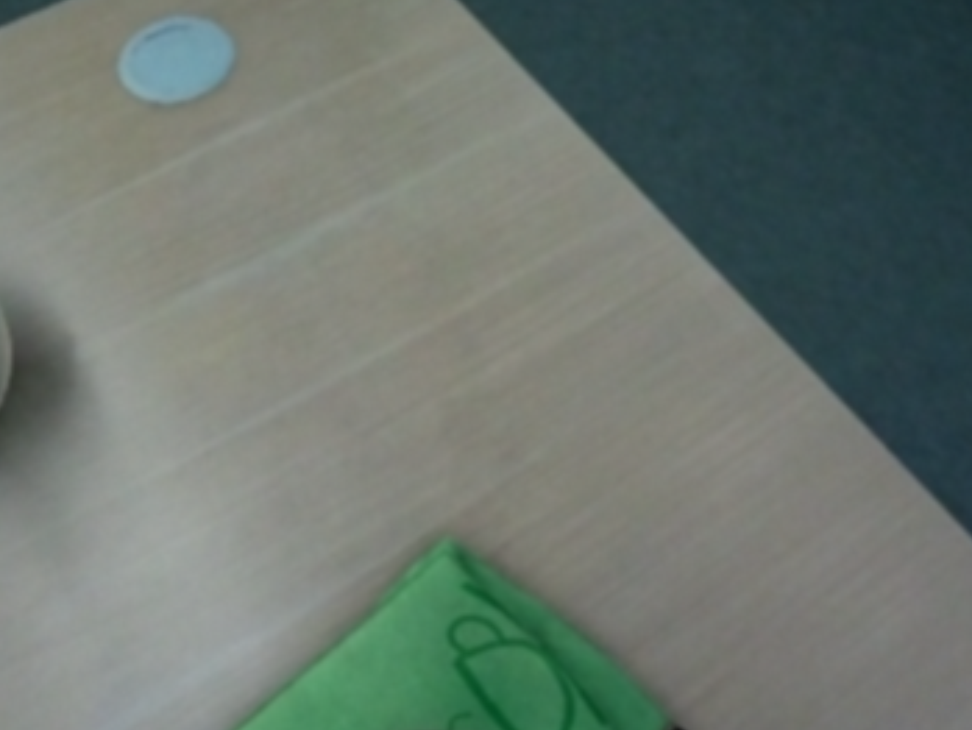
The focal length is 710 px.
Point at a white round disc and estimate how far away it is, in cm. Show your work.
Position in the image: (174, 43)
Opposite edges: (121, 77), (230, 41)
Span in pixels = sqrt((230 - 121)**2 + (77 - 41)**2) = 115 px
Real span ~ 7.5 cm
Depth = focal length * real span / span in pixels = 710 * 7.5 / 115 = 46.3 cm
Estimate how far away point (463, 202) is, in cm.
41.5
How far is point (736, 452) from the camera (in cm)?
35.1
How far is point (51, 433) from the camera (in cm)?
36.7
